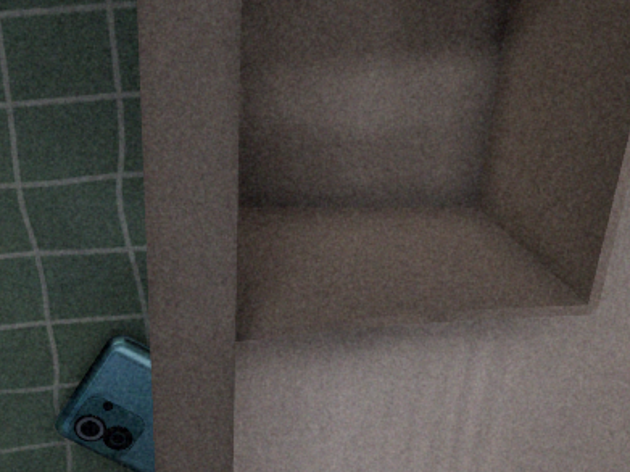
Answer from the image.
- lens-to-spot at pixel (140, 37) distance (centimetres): 6.2
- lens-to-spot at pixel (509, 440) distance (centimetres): 15.2
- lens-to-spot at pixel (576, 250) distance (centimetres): 9.7
